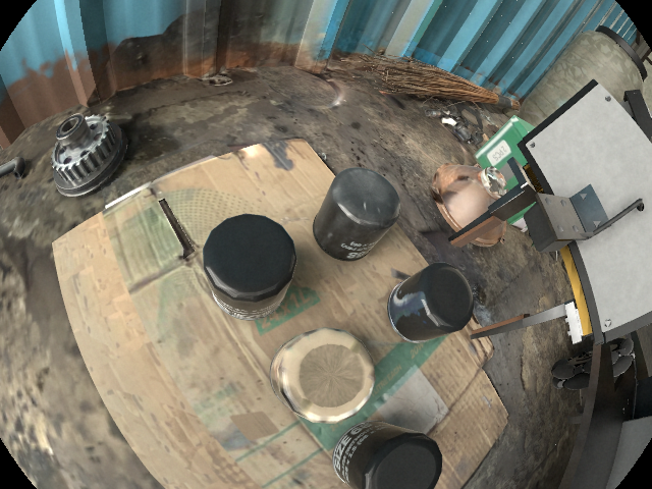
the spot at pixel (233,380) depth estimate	18.0 cm
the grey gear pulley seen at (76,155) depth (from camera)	18.5 cm
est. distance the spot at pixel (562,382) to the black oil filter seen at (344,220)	35.5 cm
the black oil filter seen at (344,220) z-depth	20.7 cm
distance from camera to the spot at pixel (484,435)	20.3 cm
